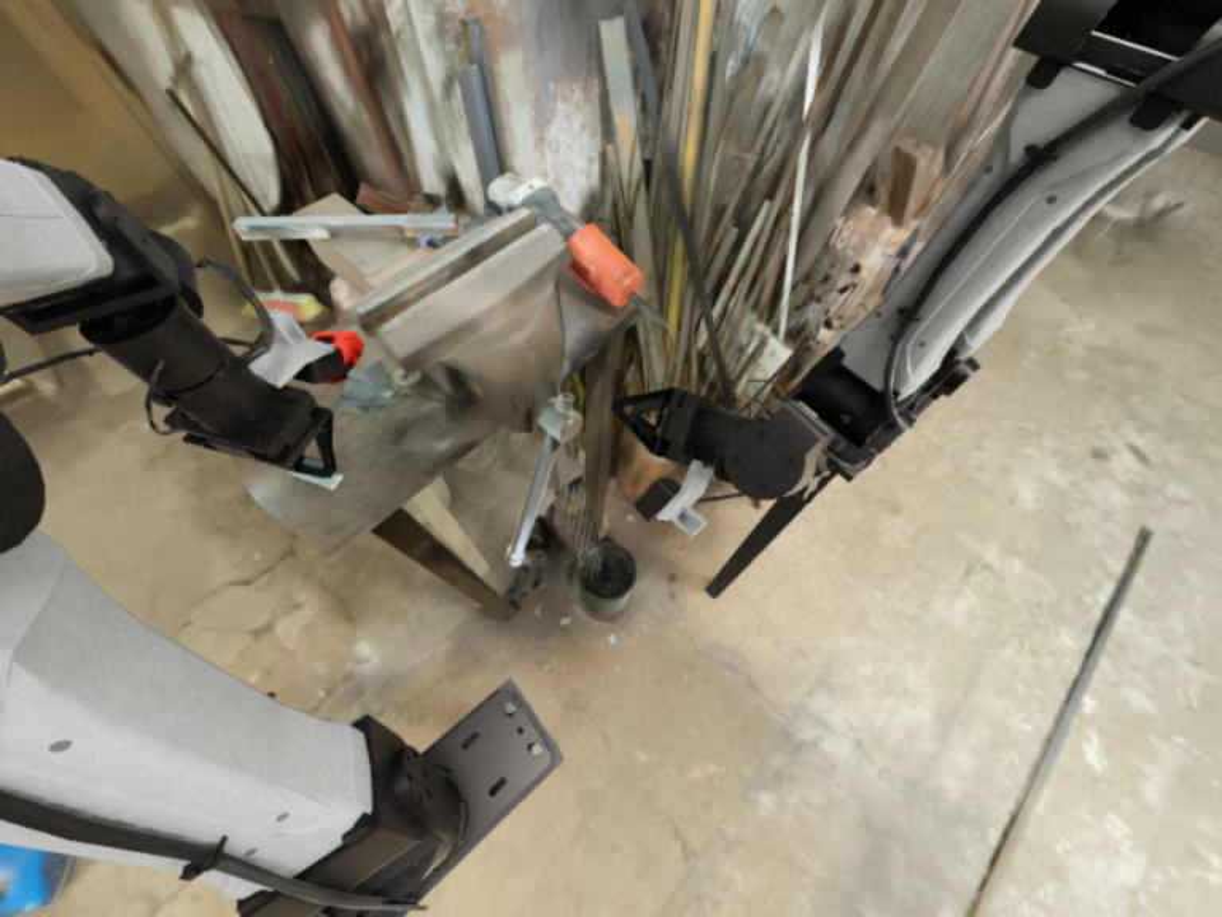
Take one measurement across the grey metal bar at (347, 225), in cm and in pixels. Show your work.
Real span ≈ 26.6 cm
Endpoints: (233, 228), (461, 224)
Span in pixels = √((461 - 233)² + (228 - 224)²) = 228 px
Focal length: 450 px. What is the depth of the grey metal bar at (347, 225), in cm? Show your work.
Distance from the camera = focal length · real span / span in pixels = 450 · 26.6 / 228 = 52.5 cm
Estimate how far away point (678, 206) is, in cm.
80.8
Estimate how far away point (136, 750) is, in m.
0.143
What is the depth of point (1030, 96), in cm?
21.6
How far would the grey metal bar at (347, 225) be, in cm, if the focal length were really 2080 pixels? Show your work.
Distance from the camera = focal length · real span / span in pixels = 2080 · 26.6 / 228 = 242.7 cm
